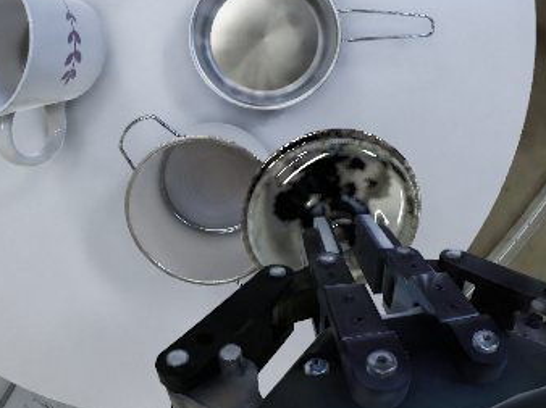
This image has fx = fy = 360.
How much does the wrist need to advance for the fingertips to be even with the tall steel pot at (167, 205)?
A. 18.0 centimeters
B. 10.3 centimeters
B
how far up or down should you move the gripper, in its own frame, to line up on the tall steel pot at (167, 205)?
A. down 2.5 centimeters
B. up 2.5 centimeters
A
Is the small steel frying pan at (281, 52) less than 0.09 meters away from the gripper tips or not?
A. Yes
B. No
B
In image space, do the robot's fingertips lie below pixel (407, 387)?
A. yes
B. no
B
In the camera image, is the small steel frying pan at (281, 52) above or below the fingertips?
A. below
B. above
B
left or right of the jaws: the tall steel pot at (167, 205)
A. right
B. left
B
